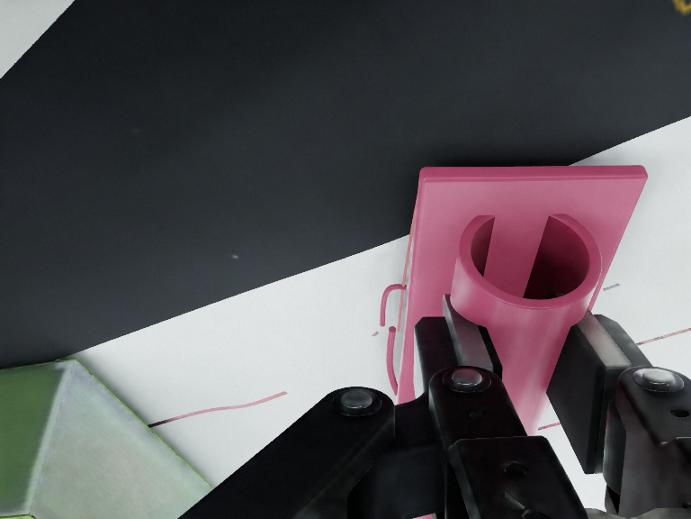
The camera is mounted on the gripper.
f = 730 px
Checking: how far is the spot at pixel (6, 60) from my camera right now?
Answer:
7.5 centimetres
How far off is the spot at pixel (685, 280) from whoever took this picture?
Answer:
17.9 centimetres
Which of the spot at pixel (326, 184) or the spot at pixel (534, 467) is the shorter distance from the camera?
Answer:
the spot at pixel (534, 467)
